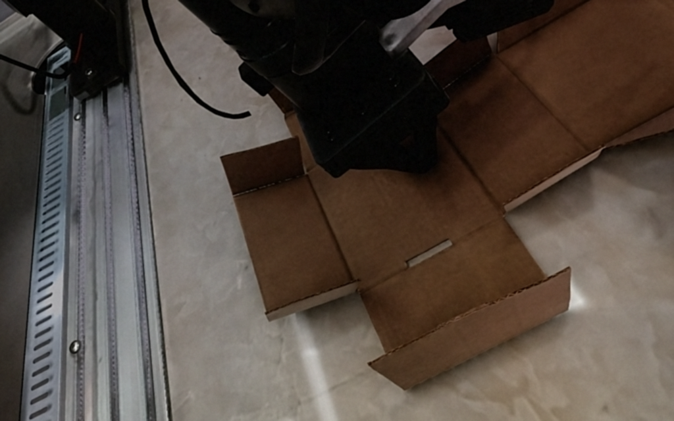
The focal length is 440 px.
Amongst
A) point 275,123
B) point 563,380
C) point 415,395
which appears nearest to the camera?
point 563,380

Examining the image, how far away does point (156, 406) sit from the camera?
303 millimetres

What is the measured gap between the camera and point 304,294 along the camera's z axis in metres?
0.28

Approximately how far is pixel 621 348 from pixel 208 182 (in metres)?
0.31

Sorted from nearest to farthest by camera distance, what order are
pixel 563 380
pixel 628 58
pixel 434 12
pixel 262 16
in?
pixel 262 16 → pixel 434 12 → pixel 563 380 → pixel 628 58

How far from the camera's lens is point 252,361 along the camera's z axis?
29.1 cm

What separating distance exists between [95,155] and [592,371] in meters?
0.47

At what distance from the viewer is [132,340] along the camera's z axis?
1.101 feet

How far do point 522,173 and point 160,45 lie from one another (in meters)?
0.21

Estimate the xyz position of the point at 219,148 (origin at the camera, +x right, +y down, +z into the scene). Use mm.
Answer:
(-104, -54, 392)

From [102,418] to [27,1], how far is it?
42.1 cm

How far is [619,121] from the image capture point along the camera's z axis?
0.26m

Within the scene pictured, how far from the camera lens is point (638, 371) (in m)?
0.21

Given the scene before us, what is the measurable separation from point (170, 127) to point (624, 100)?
0.37 meters

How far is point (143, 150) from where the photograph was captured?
434mm

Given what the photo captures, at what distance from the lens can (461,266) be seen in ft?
0.86

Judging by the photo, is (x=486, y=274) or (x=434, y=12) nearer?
(x=434, y=12)

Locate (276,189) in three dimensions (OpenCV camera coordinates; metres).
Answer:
(-0.045, -0.015, 0.331)

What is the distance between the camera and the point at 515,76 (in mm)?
294

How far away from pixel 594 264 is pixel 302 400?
0.18 m

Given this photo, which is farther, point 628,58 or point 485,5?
point 628,58

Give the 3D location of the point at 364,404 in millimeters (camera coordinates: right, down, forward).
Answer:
(16, 110, 252)

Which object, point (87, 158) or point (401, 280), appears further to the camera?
point (87, 158)
